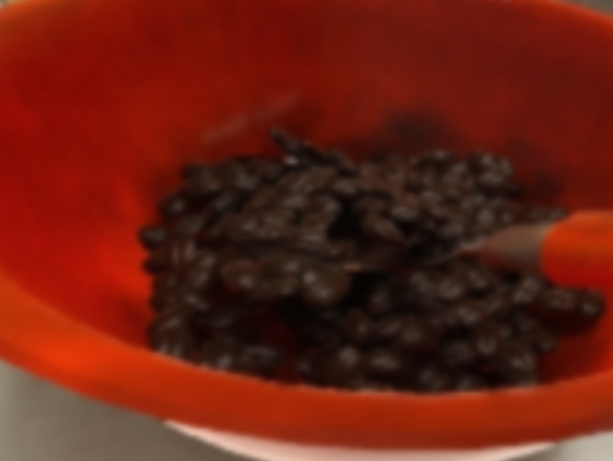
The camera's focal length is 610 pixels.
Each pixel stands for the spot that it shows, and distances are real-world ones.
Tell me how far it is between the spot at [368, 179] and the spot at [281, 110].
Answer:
about 44 mm
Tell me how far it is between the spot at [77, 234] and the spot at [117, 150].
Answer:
about 28 mm
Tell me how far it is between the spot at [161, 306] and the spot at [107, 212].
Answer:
about 26 mm
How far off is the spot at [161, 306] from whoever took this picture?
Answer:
about 137 mm
